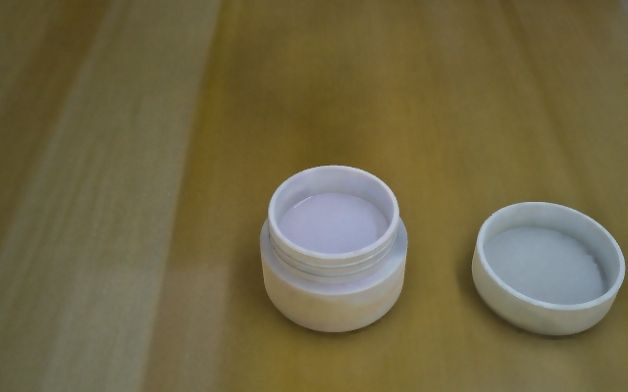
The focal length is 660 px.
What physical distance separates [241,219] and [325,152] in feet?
0.116

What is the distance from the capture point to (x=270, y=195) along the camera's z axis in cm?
18.5

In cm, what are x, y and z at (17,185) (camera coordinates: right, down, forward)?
(-8.5, -0.3, 19.0)

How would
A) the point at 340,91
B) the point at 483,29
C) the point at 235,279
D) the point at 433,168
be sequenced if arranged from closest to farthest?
the point at 235,279
the point at 433,168
the point at 340,91
the point at 483,29

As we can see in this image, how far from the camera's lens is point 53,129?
20.9cm

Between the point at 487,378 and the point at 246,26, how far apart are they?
163 millimetres

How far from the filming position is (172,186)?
189 millimetres

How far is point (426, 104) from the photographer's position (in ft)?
0.702

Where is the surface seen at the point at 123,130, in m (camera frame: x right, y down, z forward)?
(-0.060, -0.020, 0.208)

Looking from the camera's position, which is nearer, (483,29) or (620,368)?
(620,368)

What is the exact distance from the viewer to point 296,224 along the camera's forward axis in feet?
0.505

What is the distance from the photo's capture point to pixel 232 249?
171 mm

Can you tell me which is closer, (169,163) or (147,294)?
(147,294)

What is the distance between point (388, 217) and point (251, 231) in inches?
1.62

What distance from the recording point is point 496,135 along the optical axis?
0.662 ft

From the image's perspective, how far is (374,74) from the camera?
0.744 ft

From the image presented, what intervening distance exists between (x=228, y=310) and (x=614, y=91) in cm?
14.6

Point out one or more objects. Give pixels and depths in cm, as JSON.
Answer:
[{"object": "open white gel pot", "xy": [338, 244], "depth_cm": 14.9}, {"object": "white lid", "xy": [546, 273], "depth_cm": 15.8}]
